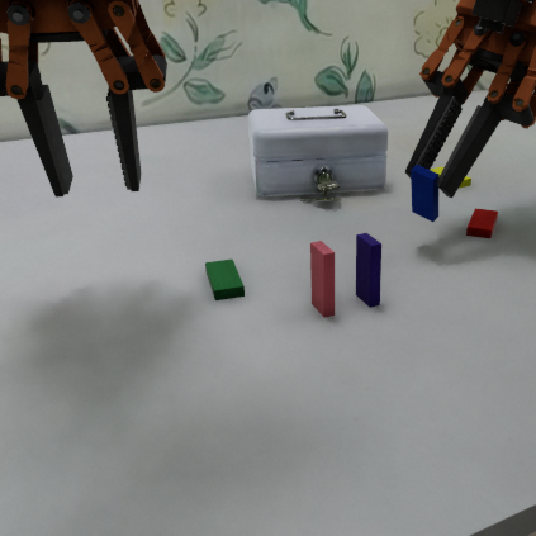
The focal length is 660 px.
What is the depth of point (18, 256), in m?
0.475
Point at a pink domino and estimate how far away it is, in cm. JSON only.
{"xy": [322, 292], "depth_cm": 39.3}
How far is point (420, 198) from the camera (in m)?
0.469
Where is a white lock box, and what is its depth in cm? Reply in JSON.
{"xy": [280, 156], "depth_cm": 57.1}
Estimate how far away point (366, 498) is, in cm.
26.9
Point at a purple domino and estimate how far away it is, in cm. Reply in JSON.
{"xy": [371, 276], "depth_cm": 40.2}
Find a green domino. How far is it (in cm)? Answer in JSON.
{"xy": [227, 271], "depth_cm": 43.8}
